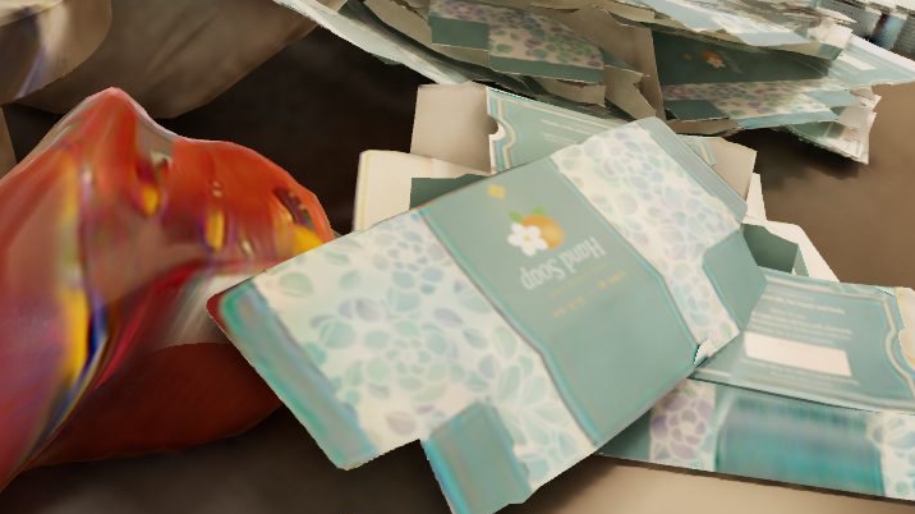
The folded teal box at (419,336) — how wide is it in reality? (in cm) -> 7.1 cm
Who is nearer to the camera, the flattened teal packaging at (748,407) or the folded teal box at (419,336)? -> The folded teal box
